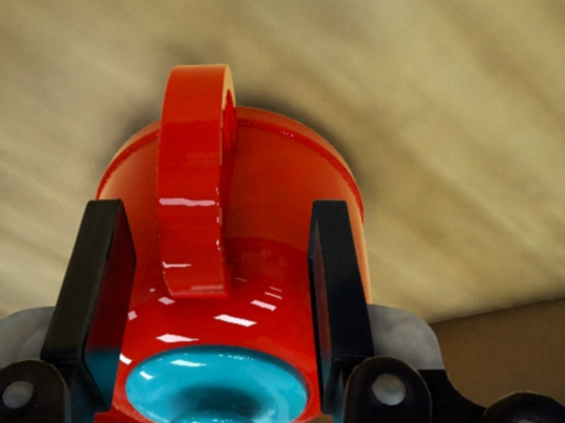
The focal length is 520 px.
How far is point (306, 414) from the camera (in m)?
0.172
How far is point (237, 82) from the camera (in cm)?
18.7
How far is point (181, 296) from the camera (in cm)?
12.7
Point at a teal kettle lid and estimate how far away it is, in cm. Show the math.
Position in the image: (215, 406)
Endpoints: (124, 388), (306, 388)
Size in pixels = 306 - 124 = 182 px
Actual size ≈ 5.4 cm
Depth = focal length × actual size / size in pixels = 520 × 5.4 / 182 = 15.4 cm
